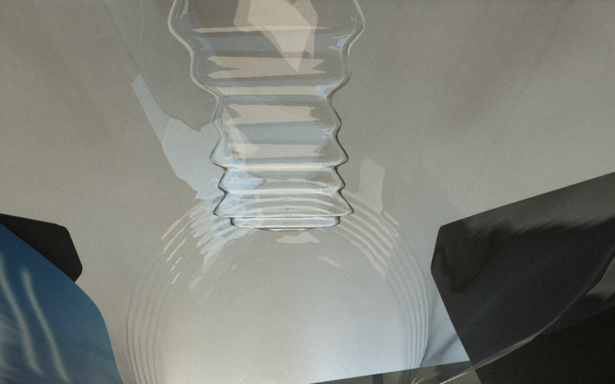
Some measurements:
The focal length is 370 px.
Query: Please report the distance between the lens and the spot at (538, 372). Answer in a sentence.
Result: The picture puts the spot at (538, 372) at a depth of 0.044 m.
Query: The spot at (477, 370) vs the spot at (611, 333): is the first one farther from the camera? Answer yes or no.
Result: Yes.
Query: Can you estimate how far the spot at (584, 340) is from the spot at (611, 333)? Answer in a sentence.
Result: distance from the spot at (611, 333) to the spot at (584, 340) is roughly 0.004 m
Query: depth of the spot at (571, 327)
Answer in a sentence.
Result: Relative to the camera, the spot at (571, 327) sits at a depth of 0.038 m.
